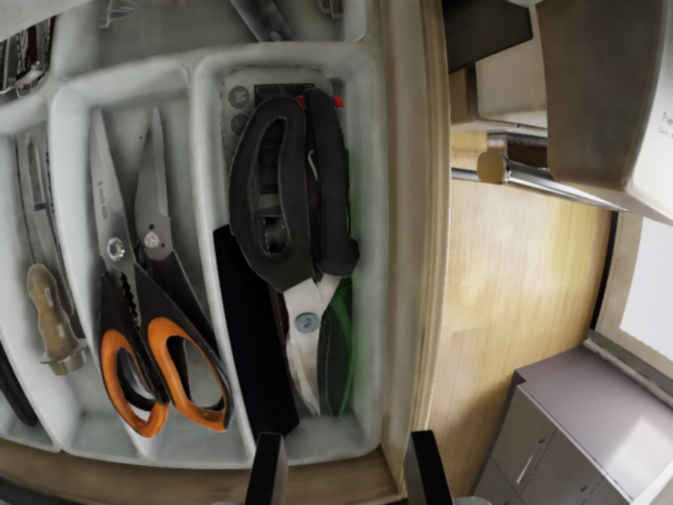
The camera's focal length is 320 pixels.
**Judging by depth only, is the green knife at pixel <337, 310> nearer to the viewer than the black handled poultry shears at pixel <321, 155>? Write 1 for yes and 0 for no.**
0

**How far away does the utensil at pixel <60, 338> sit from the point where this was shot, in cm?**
~17.0 centimeters

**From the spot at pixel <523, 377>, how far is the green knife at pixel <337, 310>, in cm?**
~145.3 centimeters

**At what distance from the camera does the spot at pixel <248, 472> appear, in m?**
~0.208 meters

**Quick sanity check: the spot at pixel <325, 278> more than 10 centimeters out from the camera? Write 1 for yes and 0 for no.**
1

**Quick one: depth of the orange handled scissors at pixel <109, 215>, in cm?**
~15.9 centimeters

